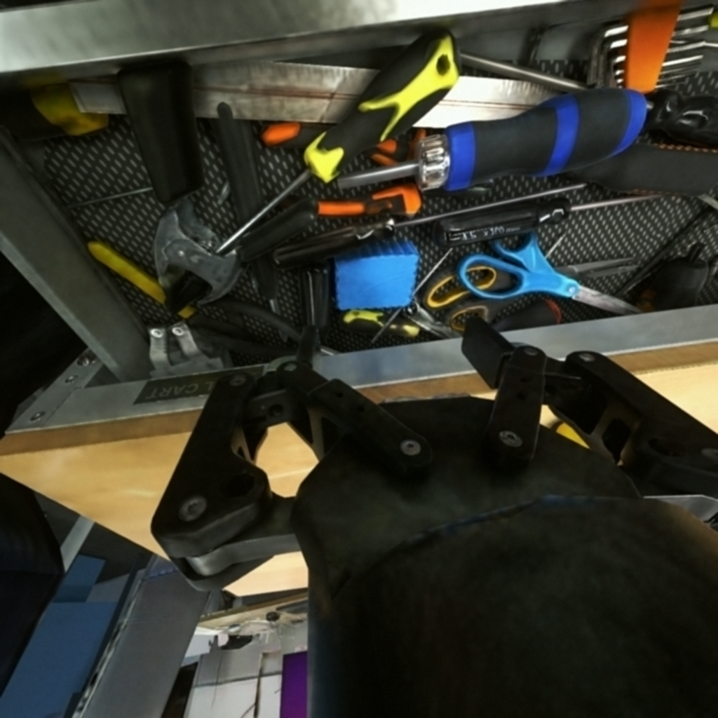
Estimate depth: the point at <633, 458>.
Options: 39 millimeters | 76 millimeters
76 millimeters
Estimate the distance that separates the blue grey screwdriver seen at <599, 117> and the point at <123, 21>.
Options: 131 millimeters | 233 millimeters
233 millimeters
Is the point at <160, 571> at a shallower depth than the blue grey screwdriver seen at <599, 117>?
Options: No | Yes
No
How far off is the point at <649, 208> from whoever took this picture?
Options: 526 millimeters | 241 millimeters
241 millimeters
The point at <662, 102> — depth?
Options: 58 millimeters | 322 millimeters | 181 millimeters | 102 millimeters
181 millimeters
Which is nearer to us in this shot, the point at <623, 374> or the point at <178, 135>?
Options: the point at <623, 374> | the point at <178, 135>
the point at <623, 374>
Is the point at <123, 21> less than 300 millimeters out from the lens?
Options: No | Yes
Yes
